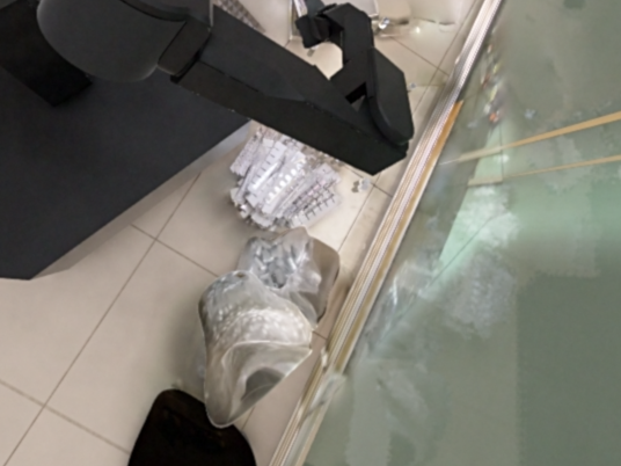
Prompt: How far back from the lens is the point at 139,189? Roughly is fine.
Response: Depth: 31 inches.

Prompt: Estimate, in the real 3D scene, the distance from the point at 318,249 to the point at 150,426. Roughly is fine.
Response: 20 inches or so.

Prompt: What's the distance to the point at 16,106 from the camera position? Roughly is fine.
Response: That's 28 inches.

